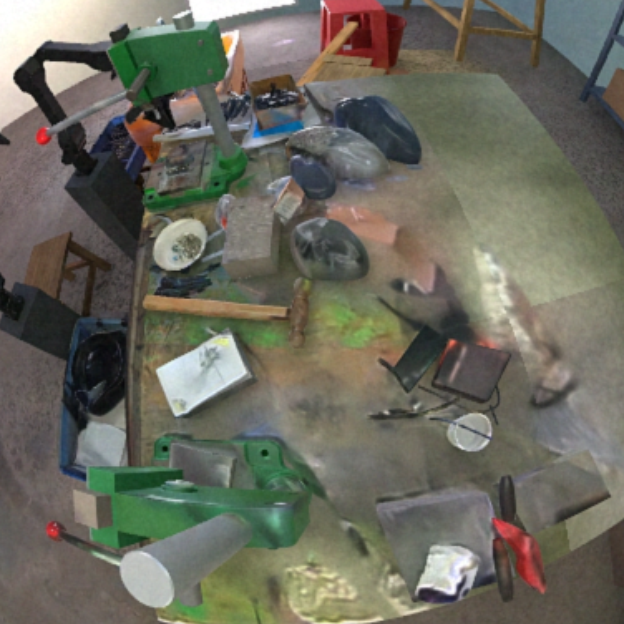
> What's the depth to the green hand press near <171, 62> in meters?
0.434 meters.
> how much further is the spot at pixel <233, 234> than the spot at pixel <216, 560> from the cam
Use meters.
0.414 meters.
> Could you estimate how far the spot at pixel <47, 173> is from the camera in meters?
1.764 meters.
